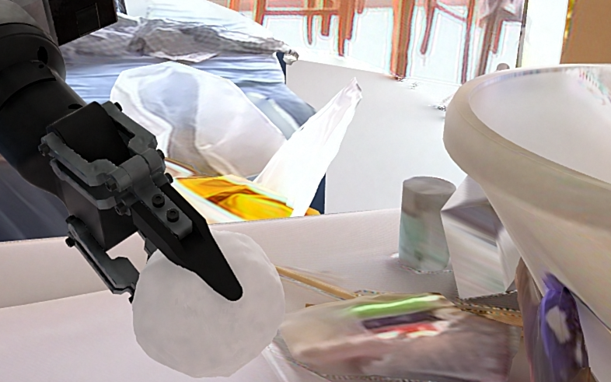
The camera depth at the thin wooden stick @ (312, 284) is 71.8 centimetres.
Seen from the camera, pixel (489, 89) lies at a depth of 59.9 centimetres.
In this photo, of pixel (306, 155) and pixel (140, 299), the more distant one is pixel (306, 155).
From the lens, the small white ball @ (214, 334) is about 37.2 centimetres away.
Looking at pixel (213, 327) and pixel (39, 162), the one further back is pixel (39, 162).
